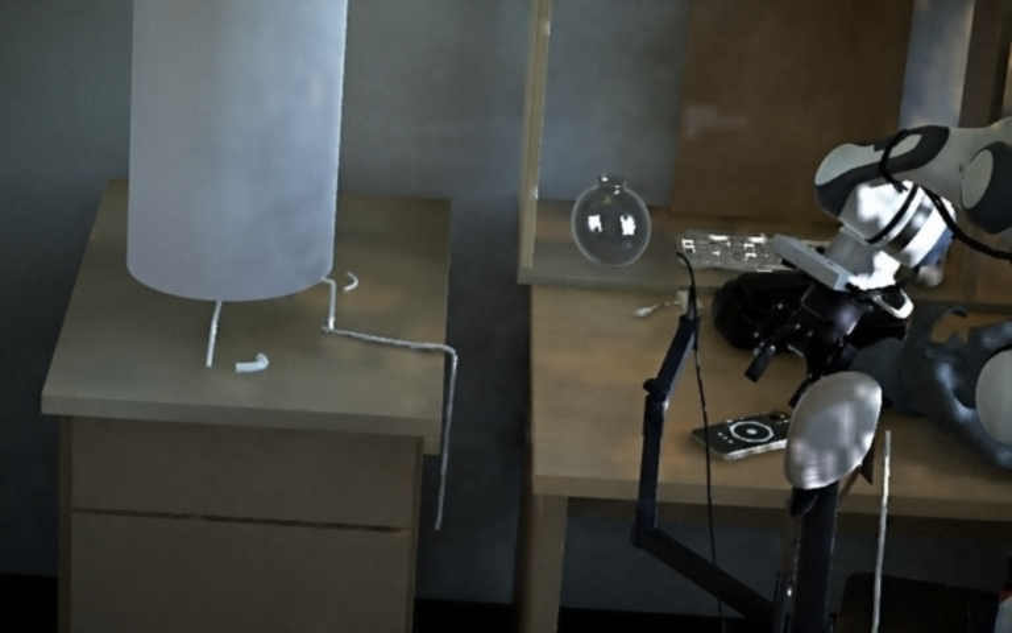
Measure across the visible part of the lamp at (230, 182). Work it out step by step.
Actual span: about 26.8 cm
Endpoints: (129, 180), (337, 185)
Apparent span = sqrt((337 - 129)^2 + (185 - 180)^2) = 208 px
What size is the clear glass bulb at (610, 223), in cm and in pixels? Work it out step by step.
Actual span: about 11.7 cm
Endpoints: (581, 194), (641, 253)
Apparent span = sqrt((641 - 581)^2 + (253 - 194)^2) = 84 px
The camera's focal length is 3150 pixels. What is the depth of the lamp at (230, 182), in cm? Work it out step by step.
Distance = focal length * actual span / apparent span = 3150 * 26.8 / 208 = 405.9 cm
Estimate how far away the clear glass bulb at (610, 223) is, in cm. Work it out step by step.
Distance = focal length * actual span / apparent span = 3150 * 11.7 / 84 = 438.8 cm
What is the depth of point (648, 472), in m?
3.54
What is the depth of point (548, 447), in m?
3.89
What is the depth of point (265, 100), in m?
3.94
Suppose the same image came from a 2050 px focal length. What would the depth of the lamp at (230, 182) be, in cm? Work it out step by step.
Distance = focal length * actual span / apparent span = 2050 * 26.8 / 208 = 264.1 cm
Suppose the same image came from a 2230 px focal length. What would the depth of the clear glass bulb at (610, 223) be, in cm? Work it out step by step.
Distance = focal length * actual span / apparent span = 2230 * 11.7 / 84 = 310.6 cm
